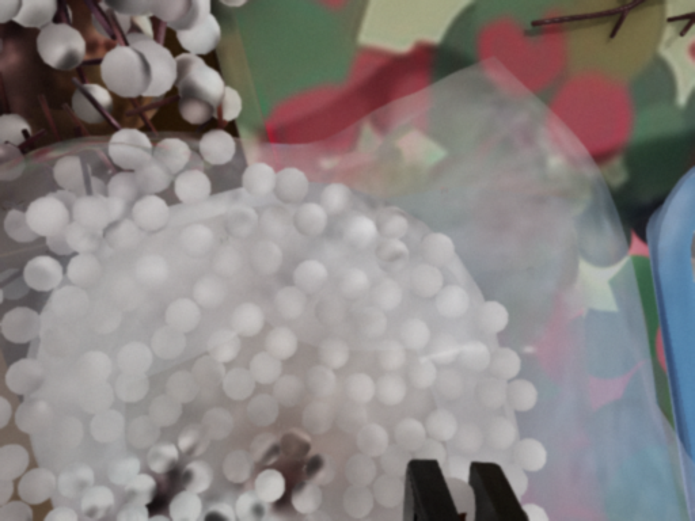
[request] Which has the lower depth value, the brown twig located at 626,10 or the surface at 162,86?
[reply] The surface at 162,86
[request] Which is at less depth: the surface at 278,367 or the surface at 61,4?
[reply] The surface at 61,4
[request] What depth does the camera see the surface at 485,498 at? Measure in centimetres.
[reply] Approximately 14.4 cm
